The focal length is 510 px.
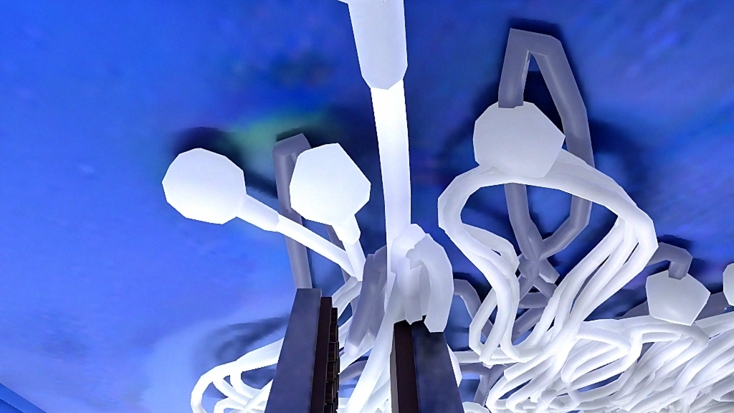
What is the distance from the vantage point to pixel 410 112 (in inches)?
3.88

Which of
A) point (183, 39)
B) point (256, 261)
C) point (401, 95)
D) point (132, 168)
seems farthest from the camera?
point (256, 261)

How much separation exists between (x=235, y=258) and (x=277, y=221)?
0.030 m

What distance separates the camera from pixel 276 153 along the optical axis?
0.332 feet

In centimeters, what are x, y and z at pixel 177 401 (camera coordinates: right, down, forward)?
(-8.0, 8.2, 21.8)

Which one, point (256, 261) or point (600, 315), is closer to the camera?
point (256, 261)

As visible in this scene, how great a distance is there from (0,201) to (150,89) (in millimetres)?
54

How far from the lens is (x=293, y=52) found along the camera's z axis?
88 mm

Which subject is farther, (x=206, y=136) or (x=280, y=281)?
(x=280, y=281)

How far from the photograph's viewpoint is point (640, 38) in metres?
0.087

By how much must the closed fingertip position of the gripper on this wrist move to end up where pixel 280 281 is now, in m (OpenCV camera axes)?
(-0.024, -0.004, 0.046)

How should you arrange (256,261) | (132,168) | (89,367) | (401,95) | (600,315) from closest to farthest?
(401,95) → (132,168) → (256,261) → (600,315) → (89,367)

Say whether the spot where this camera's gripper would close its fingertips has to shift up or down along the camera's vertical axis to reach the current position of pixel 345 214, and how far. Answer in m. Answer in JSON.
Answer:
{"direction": "up", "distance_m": 0.024}

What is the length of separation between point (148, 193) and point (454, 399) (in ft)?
0.262

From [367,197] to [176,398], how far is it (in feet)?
0.527

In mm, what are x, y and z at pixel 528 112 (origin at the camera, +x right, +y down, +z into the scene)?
(29, -17, 92)

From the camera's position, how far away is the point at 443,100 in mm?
96

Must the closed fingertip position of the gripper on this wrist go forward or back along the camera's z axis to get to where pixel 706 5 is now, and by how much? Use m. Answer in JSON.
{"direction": "back", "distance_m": 0.017}

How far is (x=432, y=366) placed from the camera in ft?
0.267

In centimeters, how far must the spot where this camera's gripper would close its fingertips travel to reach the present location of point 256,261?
4.9

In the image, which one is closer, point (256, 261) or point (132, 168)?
point (132, 168)

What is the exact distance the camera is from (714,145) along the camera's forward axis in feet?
0.350

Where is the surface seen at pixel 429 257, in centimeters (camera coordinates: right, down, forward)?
(0.9, 0.7, 7.3)

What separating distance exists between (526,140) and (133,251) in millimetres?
100

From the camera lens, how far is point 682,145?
106 millimetres

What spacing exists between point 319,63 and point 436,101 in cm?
2.3

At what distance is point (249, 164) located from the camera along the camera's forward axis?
0.109 meters
